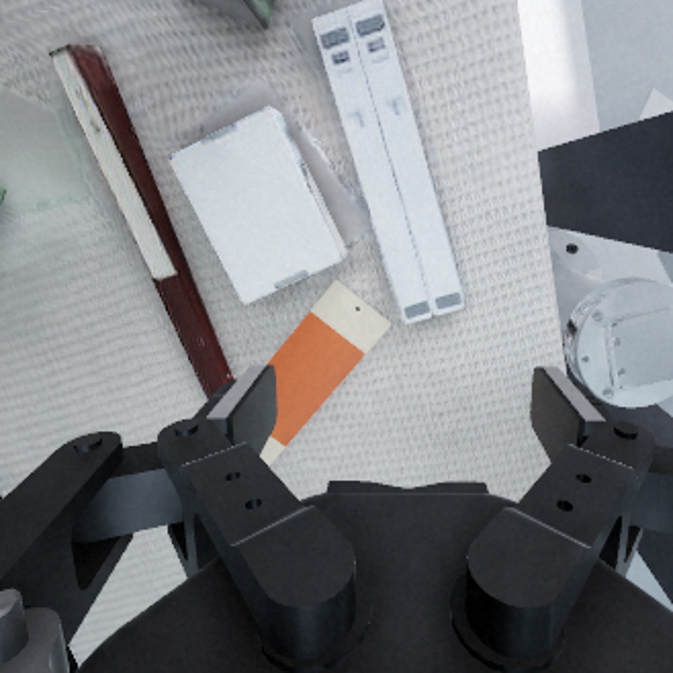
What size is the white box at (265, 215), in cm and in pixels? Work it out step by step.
Actual size ≈ 13.3 cm
Opposite edges: (221, 129), (298, 279)
Apparent size = sqrt((298 - 221)^2 + (279 - 129)^2) = 169 px
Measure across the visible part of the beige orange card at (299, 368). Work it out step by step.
Actual size ≈ 6.7 cm
Opposite edges: (278, 349), (330, 394)
Apparent size = sqrt((330 - 278)^2 + (394 - 349)^2) = 69 px
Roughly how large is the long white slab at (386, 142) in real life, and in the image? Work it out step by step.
Actual size ≈ 26.4 cm
Opposite edges: (347, 10), (437, 314)
Apparent size = sqrt((437 - 347)^2 + (314 - 10)^2) = 317 px
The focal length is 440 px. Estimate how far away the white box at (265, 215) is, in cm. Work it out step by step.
Distance = focal length * actual size / apparent size = 440 * 13.3 / 169 = 34.6 cm
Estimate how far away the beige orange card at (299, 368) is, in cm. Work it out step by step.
Distance = focal length * actual size / apparent size = 440 * 6.7 / 69 = 42.7 cm
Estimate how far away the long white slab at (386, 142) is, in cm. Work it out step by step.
Distance = focal length * actual size / apparent size = 440 * 26.4 / 317 = 36.6 cm
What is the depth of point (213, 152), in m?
0.347
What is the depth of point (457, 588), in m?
0.061
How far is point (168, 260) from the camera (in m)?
0.387
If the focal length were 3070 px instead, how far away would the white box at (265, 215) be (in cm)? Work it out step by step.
Distance = focal length * actual size / apparent size = 3070 * 13.3 / 169 = 241.6 cm
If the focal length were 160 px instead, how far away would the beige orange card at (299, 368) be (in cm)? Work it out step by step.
Distance = focal length * actual size / apparent size = 160 * 6.7 / 69 = 15.5 cm
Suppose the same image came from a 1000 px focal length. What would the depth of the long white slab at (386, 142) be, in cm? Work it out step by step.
Distance = focal length * actual size / apparent size = 1000 * 26.4 / 317 = 83.3 cm
